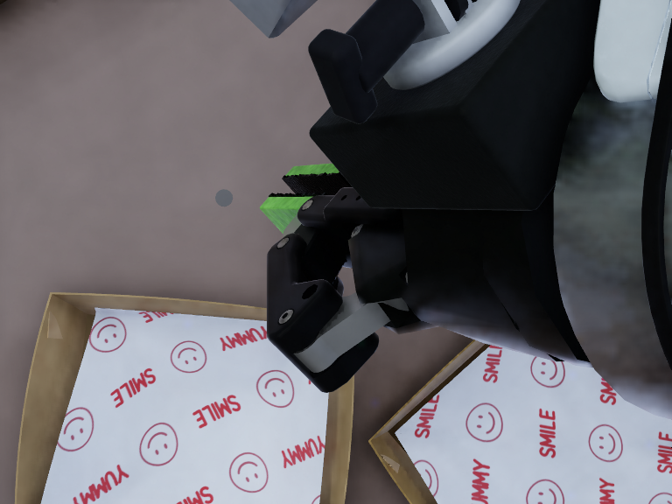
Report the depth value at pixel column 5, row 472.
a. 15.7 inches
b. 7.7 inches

a

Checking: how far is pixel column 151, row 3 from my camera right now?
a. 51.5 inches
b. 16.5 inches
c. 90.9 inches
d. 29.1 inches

b

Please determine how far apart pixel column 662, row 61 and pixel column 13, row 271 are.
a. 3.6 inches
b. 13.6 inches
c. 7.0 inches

b

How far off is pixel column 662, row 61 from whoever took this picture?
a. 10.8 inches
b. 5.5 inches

b

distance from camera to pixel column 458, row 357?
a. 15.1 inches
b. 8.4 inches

a

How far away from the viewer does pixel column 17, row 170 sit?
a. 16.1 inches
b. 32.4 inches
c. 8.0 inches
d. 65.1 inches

a

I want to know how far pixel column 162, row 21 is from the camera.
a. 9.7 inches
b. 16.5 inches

b

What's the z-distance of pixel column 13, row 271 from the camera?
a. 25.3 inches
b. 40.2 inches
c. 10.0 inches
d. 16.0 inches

d

